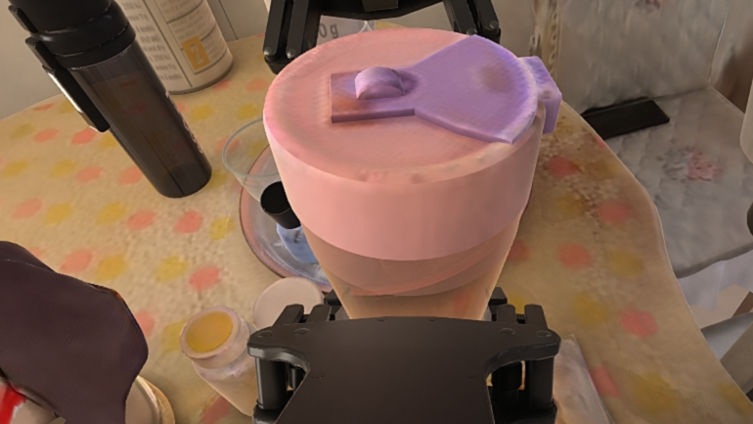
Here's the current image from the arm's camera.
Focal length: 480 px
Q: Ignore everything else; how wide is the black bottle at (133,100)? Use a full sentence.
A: In reality, the black bottle at (133,100) is 2.8 inches wide.
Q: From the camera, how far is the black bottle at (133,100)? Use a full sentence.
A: The black bottle at (133,100) has a depth from the camera of 18.5 inches.
